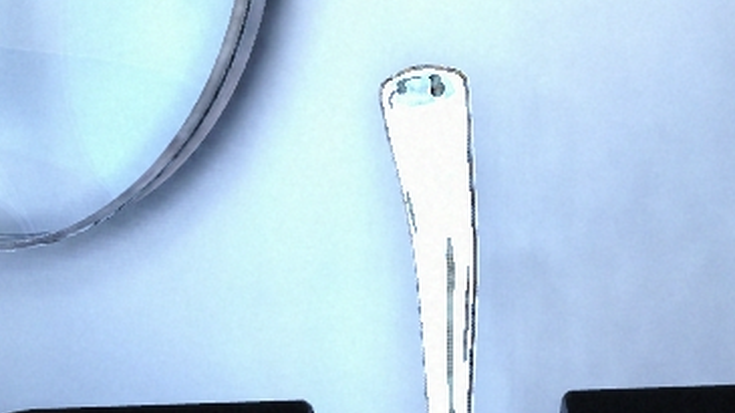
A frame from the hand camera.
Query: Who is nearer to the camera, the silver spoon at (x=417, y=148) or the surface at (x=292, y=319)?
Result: the silver spoon at (x=417, y=148)
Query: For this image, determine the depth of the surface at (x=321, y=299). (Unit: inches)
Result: ~8.3 in
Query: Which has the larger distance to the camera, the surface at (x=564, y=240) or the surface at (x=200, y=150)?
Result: the surface at (x=200, y=150)
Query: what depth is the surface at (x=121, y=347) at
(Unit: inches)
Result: ~9.2 in
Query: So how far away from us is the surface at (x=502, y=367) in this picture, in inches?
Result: ~7.7 in
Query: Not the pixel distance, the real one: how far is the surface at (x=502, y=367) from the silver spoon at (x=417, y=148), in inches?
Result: ~2.7 in
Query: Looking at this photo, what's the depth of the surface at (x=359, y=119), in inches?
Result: ~8.0 in
